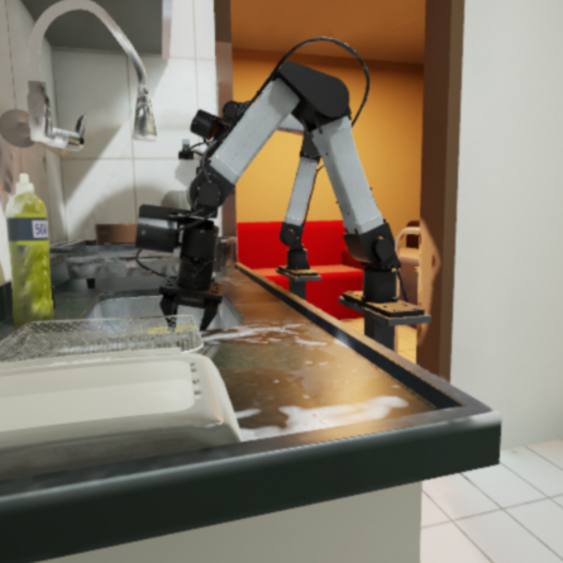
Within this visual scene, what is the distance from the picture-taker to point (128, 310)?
1.02 m

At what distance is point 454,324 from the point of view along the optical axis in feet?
5.62

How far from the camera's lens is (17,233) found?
662 millimetres

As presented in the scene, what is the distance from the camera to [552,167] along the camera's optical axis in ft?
5.69

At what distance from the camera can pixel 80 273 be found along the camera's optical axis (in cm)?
101.0

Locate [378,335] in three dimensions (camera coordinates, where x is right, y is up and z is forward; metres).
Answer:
(0.181, -0.100, 0.789)

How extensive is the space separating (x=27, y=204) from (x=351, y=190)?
527 mm

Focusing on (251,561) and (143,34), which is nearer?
(251,561)

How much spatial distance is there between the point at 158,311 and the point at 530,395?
1.68 m

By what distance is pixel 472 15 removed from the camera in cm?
154.3

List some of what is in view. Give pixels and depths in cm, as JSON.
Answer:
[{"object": "green detergent bottle", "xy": [34, 239], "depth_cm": 67.3}, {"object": "silver faucet lever", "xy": [75, 141], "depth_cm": 76.1}, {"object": "wire mesh utensil", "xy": [58, 349], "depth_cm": 55.4}, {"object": "faucet wall mount", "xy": [25, 136], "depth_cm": 76.4}]

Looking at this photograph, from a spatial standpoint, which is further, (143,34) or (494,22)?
(494,22)

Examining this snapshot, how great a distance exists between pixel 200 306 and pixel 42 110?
16.80 inches

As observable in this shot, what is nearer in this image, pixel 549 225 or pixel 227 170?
pixel 227 170

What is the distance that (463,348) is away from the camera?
1.74m

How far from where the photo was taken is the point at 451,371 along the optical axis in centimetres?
174.2

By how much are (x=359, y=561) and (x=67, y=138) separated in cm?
76.9

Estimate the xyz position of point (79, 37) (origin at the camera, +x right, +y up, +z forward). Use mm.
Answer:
(-556, 672, 1144)
